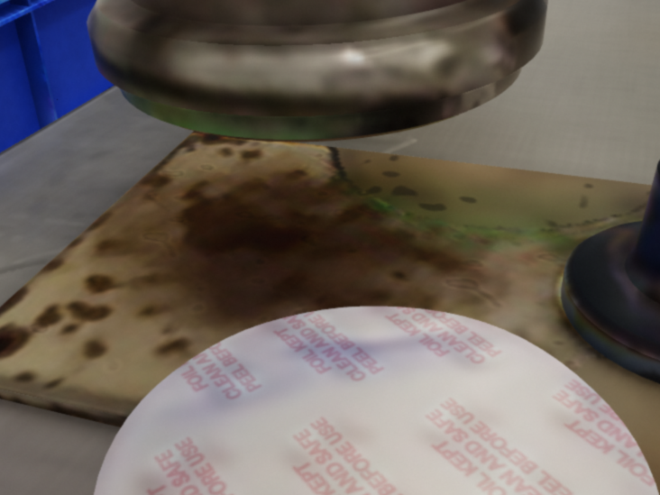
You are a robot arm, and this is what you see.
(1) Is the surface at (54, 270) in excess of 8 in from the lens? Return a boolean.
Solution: True
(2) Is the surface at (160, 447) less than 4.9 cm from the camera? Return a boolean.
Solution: False
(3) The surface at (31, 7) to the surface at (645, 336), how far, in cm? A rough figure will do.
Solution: 45 cm.
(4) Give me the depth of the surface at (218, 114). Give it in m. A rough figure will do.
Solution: 0.17 m.
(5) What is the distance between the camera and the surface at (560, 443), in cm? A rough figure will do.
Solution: 8 cm.
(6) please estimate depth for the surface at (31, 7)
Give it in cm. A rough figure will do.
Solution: 49 cm.
